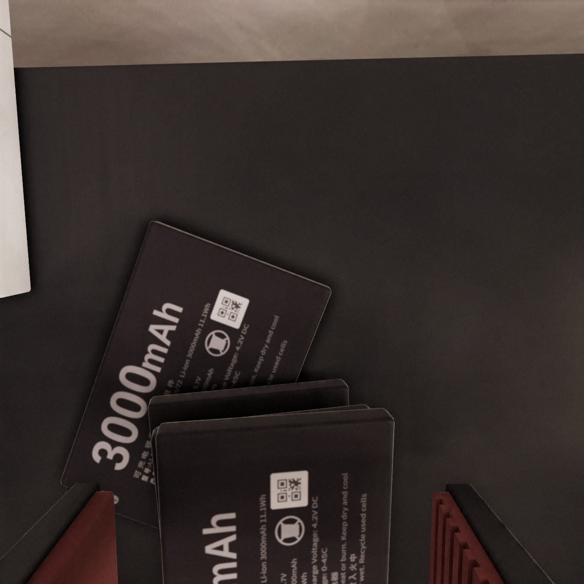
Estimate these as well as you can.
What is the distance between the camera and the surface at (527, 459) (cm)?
Looks like 13.7 cm.
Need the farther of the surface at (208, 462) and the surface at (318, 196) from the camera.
The surface at (318, 196) is the more distant one.
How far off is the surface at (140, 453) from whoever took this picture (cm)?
Roughly 12.8 cm from the viewpoint.
